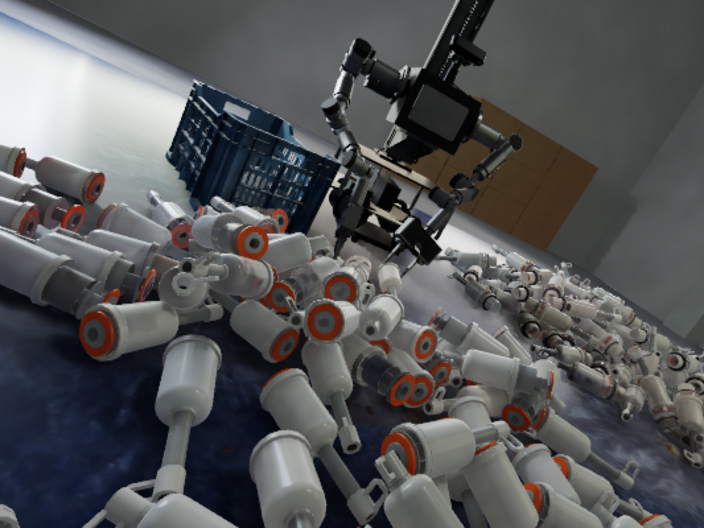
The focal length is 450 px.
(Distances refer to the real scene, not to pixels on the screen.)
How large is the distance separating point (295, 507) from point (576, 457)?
79.1 centimetres

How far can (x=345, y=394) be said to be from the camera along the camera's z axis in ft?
2.640

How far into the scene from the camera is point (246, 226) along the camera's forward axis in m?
0.878

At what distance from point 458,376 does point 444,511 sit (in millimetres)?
544

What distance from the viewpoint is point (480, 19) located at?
1.906m

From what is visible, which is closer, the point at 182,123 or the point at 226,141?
the point at 226,141

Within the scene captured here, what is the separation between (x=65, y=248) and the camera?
768 millimetres

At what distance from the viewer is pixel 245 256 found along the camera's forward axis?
0.856 m

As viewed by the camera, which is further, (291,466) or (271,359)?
(271,359)

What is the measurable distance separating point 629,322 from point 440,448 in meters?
1.788

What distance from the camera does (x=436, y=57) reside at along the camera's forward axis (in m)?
1.969

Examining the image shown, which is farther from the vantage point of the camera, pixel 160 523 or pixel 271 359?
pixel 271 359

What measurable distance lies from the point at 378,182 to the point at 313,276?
1.151m

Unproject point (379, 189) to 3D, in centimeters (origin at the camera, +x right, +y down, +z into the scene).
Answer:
(12.5, -33.2, 201.3)

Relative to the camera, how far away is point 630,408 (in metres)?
1.458

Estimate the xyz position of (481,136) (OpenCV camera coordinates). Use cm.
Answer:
(54.7, -53.8, 188.6)

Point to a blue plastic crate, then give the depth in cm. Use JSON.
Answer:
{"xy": [268, 135], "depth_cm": 133.8}

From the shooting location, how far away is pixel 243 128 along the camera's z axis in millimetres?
1297
